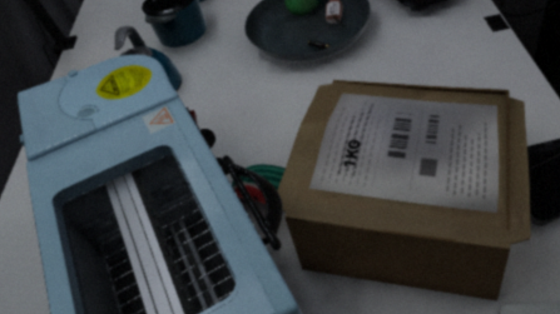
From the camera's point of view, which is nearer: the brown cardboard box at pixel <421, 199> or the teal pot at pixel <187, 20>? the brown cardboard box
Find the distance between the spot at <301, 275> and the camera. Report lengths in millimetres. 640 mm
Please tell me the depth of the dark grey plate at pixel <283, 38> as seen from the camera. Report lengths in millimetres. 981 mm
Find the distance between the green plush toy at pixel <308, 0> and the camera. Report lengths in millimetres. 991 mm
